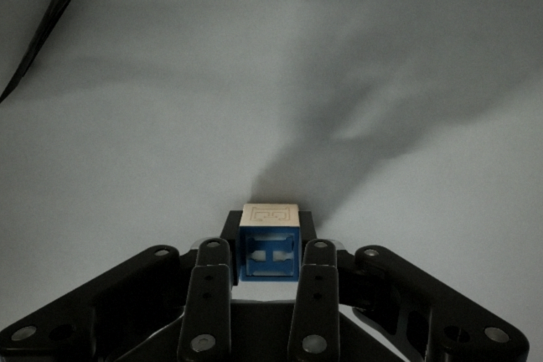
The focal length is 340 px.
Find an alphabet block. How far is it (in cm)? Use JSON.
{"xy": [275, 233], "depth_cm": 15.9}
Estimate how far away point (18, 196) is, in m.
0.19
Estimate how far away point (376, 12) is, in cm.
15.9
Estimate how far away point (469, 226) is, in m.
0.19
